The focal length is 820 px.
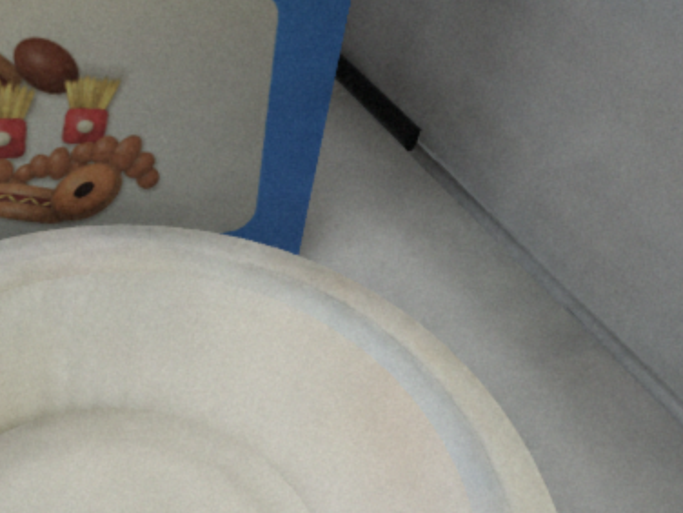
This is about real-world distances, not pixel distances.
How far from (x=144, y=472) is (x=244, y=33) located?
4.23 inches

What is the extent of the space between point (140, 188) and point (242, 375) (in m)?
0.06

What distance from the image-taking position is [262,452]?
19.3 cm

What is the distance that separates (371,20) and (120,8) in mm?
170

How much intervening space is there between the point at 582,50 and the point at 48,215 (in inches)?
6.23

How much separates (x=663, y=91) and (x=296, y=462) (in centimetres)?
13.7

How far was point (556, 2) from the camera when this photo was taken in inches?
10.08

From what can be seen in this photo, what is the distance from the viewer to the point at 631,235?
0.814ft

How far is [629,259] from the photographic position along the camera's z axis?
25.0 cm

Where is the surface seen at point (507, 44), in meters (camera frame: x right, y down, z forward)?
(0.051, -0.067, 0.275)

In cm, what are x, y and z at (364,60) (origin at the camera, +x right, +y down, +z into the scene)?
(0.8, -7.9, 34.2)

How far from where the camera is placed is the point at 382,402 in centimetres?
17.6

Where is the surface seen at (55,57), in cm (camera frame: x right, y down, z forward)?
(-6.4, -4.4, 17.8)

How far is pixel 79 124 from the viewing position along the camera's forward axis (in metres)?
0.19

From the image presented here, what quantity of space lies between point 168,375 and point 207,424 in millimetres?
16

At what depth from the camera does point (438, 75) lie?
30.6 centimetres

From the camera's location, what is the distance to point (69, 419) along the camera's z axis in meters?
0.19

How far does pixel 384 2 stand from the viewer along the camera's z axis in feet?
1.06
